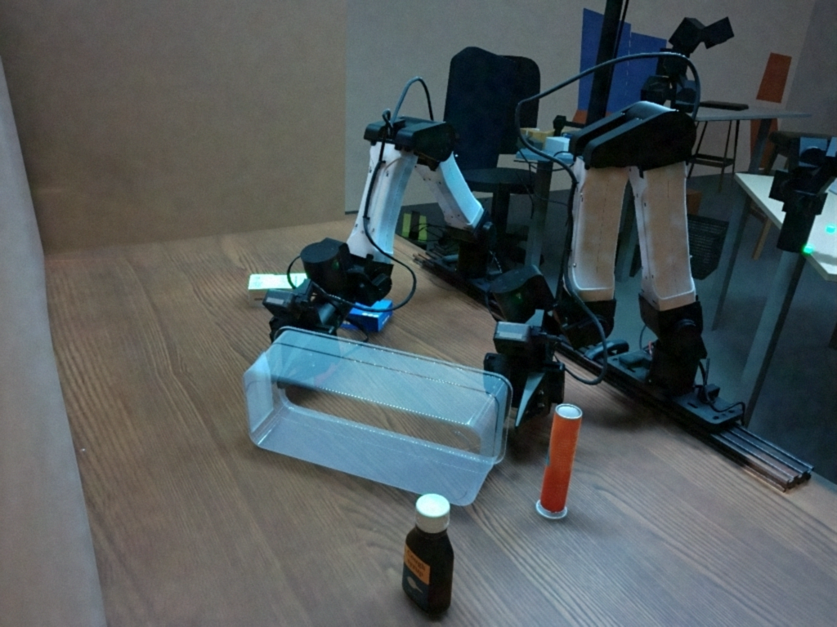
Operator: Before I pick it up, is the clear plastic container wider than 280 mm?
[A] Yes
[B] No
Robot: [B]
Operator: Estimate how far from the lens the dark bottle @ <419, 546> is.
[A] 83 mm
[B] 298 mm
[C] 566 mm
[D] 157 mm
Robot: [C]
Operator: How far is the orange tube @ <566, 421> from me, looking through this camera?
[A] 1175 mm
[B] 3743 mm
[C] 658 mm
[D] 2097 mm
Robot: [C]
